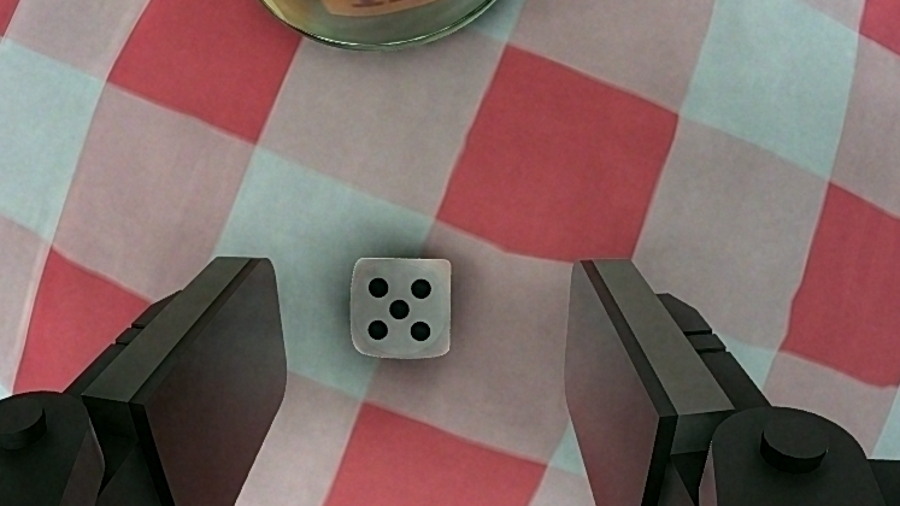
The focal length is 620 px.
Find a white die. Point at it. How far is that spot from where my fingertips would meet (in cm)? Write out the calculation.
Where the fingertips would meet: at (419, 343), depth ~ 7.8 cm
White die: at (390, 300), depth ~ 10.5 cm
Forward = object depth - fingertip depth = 10.5 - 7.8 = 2.7 cm
Right of the fingertips ~ -0.7 cm
Down from the fingertips ~ -0.1 cm
Total distance = sqrt(forward**2 + right**2 + down**2) = sqrt(2.7**2 + (-0.7)**2 + (-0.1)**2) = 2.8 cm
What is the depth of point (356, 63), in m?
0.13
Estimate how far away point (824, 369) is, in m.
0.12
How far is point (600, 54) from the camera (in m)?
0.13
